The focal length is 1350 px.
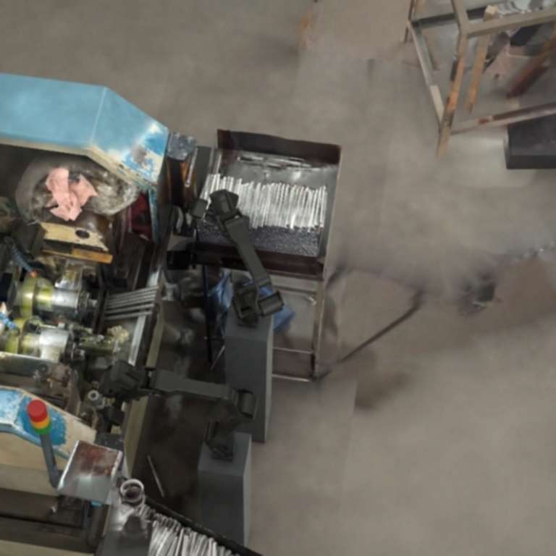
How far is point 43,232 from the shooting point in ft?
13.368

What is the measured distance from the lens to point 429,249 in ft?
17.888

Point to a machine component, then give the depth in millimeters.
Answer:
(75,300), 4054 millimeters

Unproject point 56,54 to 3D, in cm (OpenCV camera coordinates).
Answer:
(-97.3, -98.0, 590.5)

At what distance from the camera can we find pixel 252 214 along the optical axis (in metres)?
4.290

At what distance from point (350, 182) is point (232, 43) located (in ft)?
2.894

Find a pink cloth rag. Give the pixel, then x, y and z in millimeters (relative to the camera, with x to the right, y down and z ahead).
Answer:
(72, 196), at (-613, -243, 4023)

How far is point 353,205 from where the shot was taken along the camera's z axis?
18.207ft

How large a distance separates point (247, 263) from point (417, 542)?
4.827 feet

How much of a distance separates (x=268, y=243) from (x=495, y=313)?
52.87 inches

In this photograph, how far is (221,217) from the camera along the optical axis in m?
4.001

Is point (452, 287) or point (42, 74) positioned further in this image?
point (42, 74)

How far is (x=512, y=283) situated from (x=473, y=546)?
3.643 ft

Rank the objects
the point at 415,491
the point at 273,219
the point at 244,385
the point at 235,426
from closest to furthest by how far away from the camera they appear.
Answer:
the point at 235,426
the point at 273,219
the point at 244,385
the point at 415,491

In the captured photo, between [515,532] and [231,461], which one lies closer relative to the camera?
[231,461]

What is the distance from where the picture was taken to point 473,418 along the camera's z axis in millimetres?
5092

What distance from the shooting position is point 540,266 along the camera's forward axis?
5.422 metres

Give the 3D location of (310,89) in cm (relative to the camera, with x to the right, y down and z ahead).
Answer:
(14.3, -81.8, 583.7)

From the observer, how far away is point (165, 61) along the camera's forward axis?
232.12 inches
